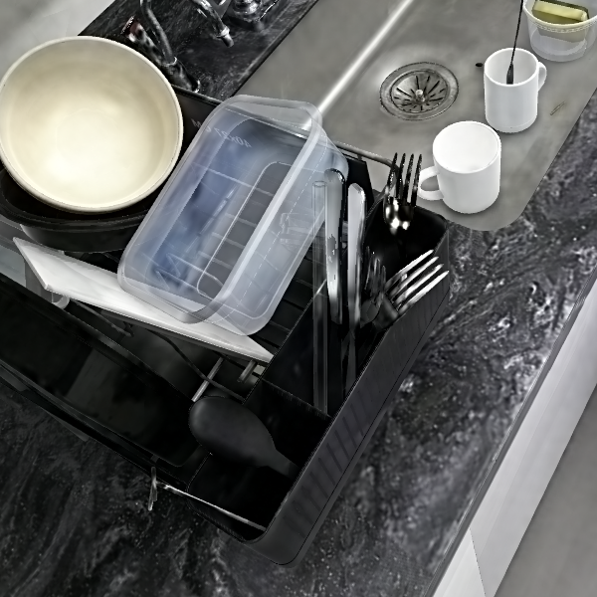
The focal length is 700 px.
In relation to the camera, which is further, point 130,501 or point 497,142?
point 497,142

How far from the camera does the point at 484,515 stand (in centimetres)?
74.9

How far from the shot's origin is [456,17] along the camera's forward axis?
3.348 feet

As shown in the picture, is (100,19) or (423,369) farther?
(100,19)

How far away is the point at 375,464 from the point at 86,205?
329mm

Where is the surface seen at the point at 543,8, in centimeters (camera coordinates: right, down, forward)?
(32.4, -38.3, 87.4)

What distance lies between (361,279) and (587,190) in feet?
1.093

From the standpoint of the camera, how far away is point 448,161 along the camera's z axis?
854 mm

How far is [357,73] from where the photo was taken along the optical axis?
1.009 m

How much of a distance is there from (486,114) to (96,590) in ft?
2.279

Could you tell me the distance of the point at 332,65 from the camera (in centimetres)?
98.4

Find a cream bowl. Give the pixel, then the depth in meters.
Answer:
(101, 107), 0.661 meters

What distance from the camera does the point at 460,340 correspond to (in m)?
0.625

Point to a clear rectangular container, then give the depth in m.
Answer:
(200, 258), 0.605 m

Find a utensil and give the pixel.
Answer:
(390, 316)

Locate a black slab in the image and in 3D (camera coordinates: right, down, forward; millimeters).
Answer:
(49, 338), at (-147, 22, 438)

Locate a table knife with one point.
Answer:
(354, 216)

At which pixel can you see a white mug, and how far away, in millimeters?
[512, 110], 855 millimeters

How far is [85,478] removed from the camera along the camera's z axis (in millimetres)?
658

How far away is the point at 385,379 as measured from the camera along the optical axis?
1.709 ft

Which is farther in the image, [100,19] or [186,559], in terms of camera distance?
[100,19]

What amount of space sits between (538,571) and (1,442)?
3.287 ft

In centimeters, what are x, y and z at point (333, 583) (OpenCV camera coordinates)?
(2.9, 21.6, 56.2)
